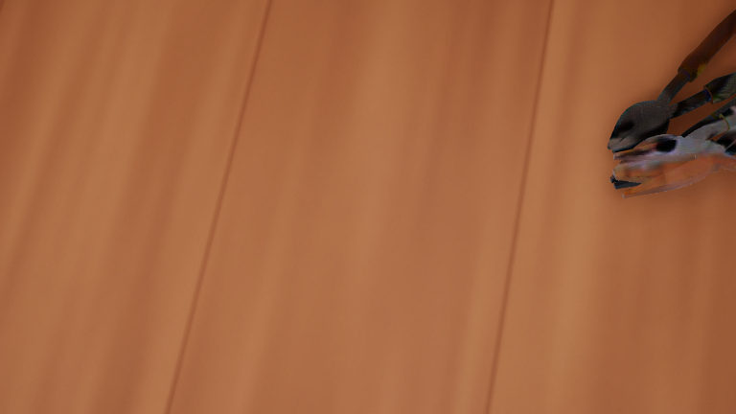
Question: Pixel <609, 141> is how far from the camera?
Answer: Approximately 4.2 feet.

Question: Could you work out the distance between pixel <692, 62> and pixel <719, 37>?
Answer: Approximately 0.1 feet.

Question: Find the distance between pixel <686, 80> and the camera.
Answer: Approximately 4.2 feet.

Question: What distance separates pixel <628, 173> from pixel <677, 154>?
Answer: Approximately 0.1 feet.

